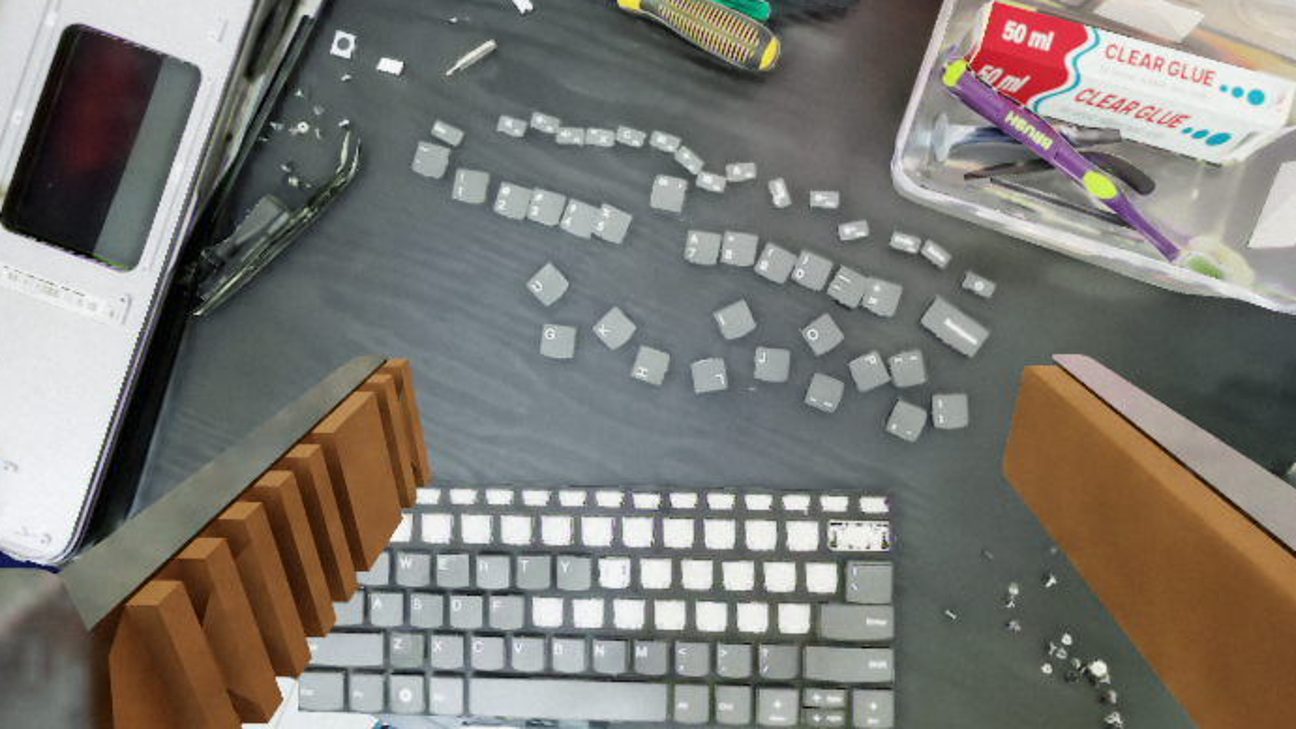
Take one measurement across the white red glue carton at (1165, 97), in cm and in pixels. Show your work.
Real size ≈ 13.5 cm
Edge pixels: (960, 42), (1288, 131)
Size in the image = √((1288 − 960)² + (131 − 42)²) = 340 px
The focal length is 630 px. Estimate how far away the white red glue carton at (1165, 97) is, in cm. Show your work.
Distance = focal length × real size ÷ size in the image = 630 × 13.5 ÷ 340 = 25.0 cm
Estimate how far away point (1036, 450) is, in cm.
6.6
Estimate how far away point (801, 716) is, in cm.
28.8
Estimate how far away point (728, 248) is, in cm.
29.1
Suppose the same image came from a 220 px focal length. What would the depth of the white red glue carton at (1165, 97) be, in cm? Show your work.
Distance = focal length × real size ÷ size in the image = 220 × 13.5 ÷ 340 = 8.7 cm
